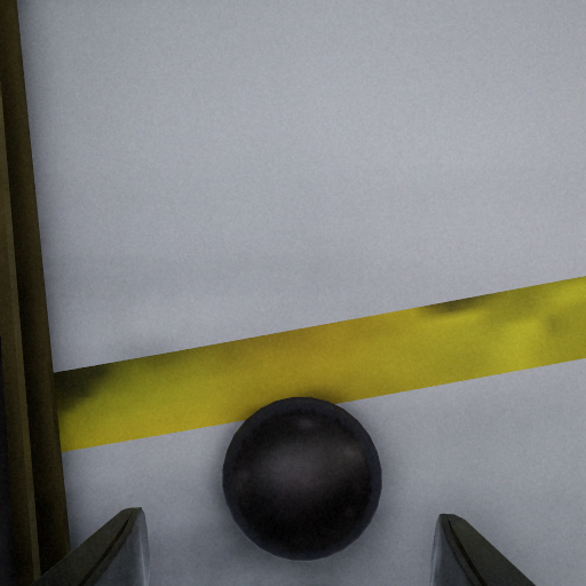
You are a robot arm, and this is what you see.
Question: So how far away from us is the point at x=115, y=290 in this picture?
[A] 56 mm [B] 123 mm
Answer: [B] 123 mm

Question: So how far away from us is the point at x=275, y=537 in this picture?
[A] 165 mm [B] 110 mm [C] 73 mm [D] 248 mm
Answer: [B] 110 mm

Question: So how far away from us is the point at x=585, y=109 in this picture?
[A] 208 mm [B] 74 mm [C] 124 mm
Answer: [C] 124 mm

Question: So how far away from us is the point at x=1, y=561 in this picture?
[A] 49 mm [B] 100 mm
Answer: [B] 100 mm

